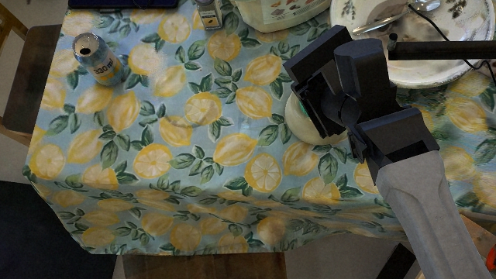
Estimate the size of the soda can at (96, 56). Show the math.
True size ≈ 12.5 cm
Edges: (77, 36), (119, 80)
Size in the image = √((119 − 77)² + (80 − 36)²) = 61 px
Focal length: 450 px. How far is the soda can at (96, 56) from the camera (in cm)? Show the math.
Depth = focal length × true size / size in the image = 450 × 12.5 / 61 = 92.2 cm
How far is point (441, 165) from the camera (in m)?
0.454
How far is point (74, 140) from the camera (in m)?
0.951
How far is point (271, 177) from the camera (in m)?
0.898
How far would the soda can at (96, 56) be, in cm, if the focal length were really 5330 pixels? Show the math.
Depth = focal length × true size / size in the image = 5330 × 12.5 / 61 = 1092.2 cm
